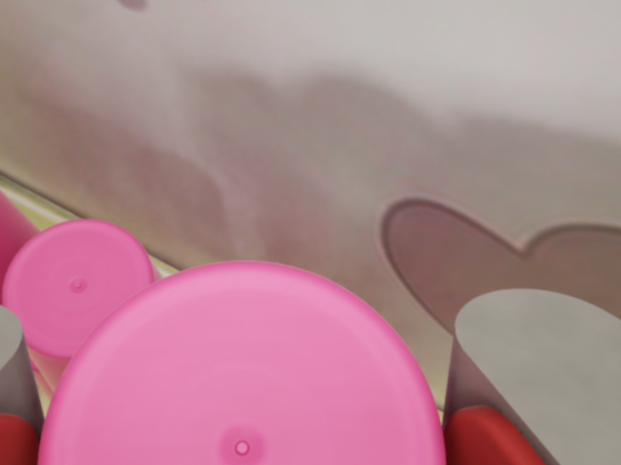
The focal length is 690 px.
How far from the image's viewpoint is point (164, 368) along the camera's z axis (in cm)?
7.5

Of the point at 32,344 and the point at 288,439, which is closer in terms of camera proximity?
the point at 288,439

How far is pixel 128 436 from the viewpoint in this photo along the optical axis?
0.072 m

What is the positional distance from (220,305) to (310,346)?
1.1cm

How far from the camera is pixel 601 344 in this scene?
0.247ft

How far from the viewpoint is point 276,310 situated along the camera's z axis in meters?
0.079

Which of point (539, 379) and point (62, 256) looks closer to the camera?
point (539, 379)

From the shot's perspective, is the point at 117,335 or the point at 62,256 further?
the point at 62,256

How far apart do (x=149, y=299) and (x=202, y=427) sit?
0.051 ft

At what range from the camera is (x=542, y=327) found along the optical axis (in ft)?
0.256

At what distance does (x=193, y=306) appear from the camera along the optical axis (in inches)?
3.08

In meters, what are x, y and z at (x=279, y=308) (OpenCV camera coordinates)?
(-0.004, 0.009, 0.079)

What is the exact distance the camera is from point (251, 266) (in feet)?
0.263

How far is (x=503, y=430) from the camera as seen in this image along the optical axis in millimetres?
66

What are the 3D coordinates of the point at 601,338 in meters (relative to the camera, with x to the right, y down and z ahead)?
(0.031, 0.011, 0.076)

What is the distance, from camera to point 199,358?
0.076 metres

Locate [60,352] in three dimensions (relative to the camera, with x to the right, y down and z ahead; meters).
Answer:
(-0.068, 0.033, 0.184)

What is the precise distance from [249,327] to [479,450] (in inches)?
1.07

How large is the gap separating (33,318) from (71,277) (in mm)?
16
